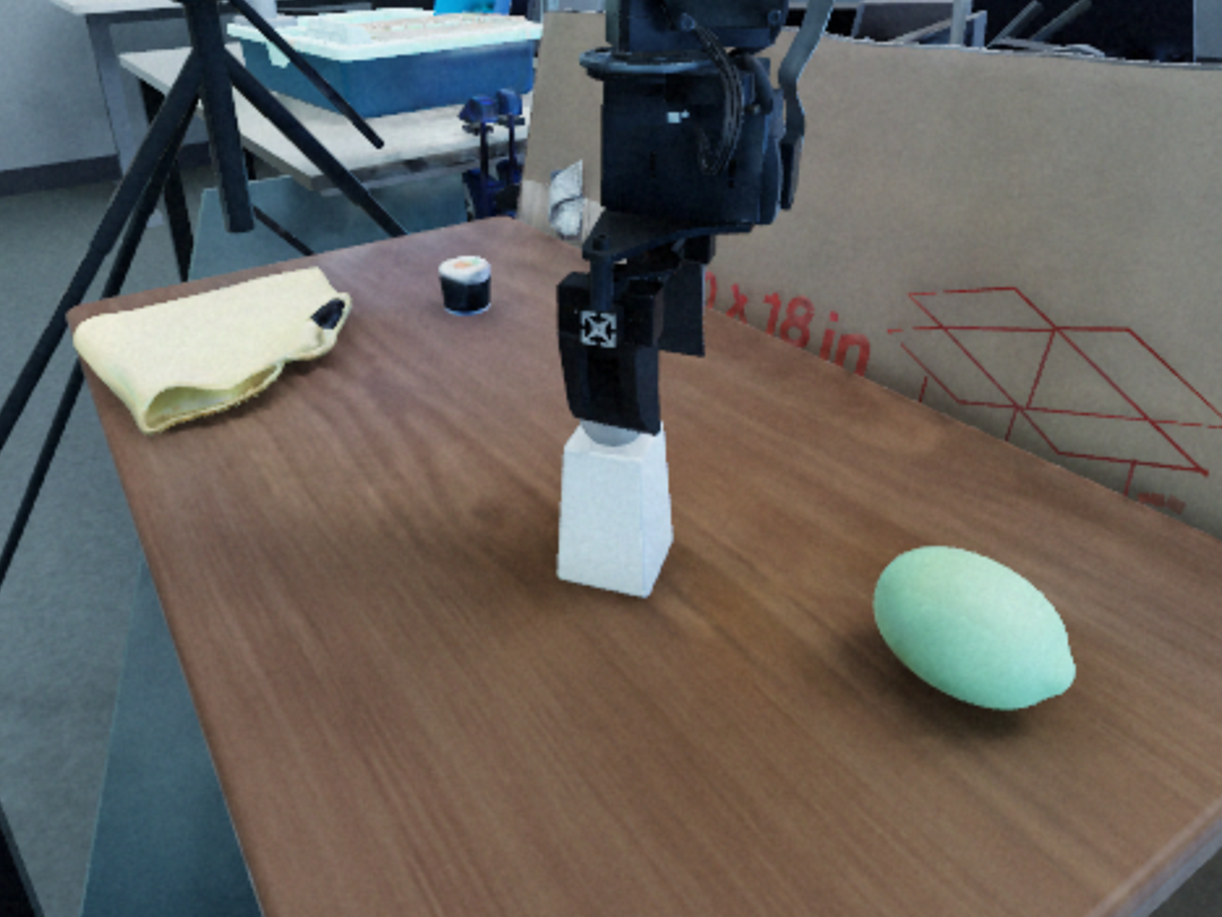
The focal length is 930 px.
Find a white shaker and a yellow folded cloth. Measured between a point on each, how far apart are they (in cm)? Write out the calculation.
White shaker: at (596, 489), depth ~ 32.2 cm
Yellow folded cloth: at (233, 330), depth ~ 52.5 cm
Difference in the image plane ~ 20.1 cm
Depth difference = 52.5 - 32.2 = 20.3 cm
Total distance = sqrt(difference in the image plane**2 + depth difference**2) = sqrt(20.1**2 + 20.3**2) = 28.6 cm
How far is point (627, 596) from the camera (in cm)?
33.3
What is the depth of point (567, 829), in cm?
24.9
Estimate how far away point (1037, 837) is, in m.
0.242
